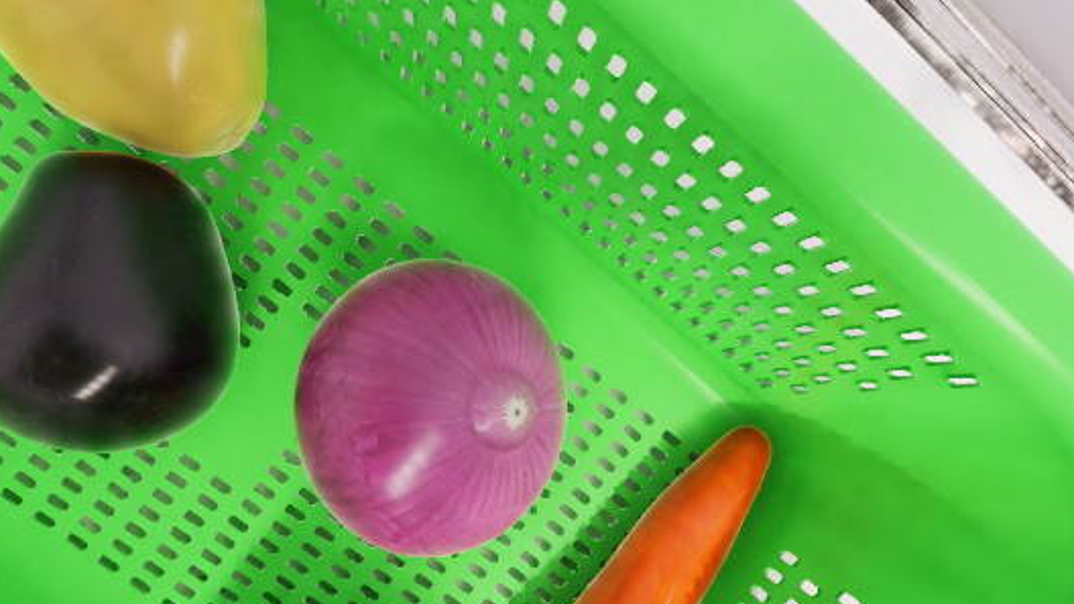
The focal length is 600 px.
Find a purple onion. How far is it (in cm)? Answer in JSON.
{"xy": [391, 371], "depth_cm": 12.7}
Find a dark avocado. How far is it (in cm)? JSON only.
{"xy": [55, 330], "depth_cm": 12.5}
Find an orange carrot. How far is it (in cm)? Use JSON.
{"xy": [700, 521], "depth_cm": 17.5}
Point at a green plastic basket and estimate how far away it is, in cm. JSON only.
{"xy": [961, 487], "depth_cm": 14.0}
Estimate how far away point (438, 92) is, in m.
0.160
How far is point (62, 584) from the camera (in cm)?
18.4
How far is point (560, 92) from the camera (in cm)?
12.6
